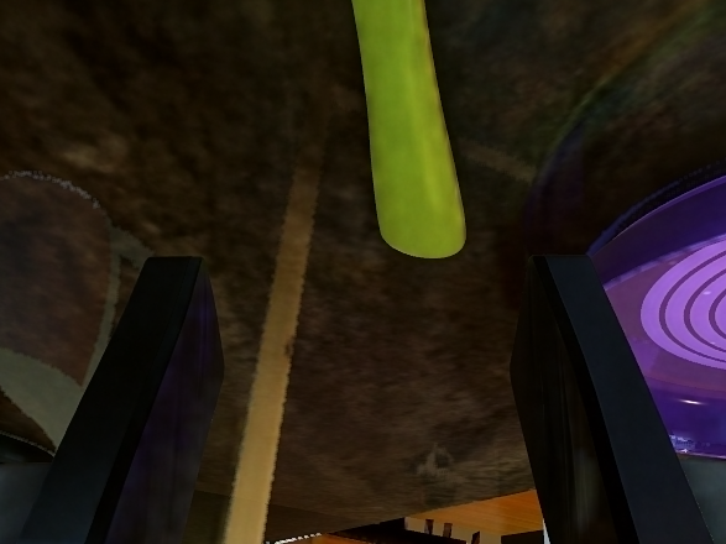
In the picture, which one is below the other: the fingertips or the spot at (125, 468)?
The spot at (125, 468)

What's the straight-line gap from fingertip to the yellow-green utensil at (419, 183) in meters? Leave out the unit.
0.070

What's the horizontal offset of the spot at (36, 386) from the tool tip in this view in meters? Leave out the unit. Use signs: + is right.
-0.171

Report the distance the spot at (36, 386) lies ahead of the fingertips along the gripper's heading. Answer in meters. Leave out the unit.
0.167

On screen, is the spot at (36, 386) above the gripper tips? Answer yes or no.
No

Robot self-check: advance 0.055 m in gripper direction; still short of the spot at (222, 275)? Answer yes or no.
Yes

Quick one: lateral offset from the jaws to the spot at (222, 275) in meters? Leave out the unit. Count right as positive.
-0.050

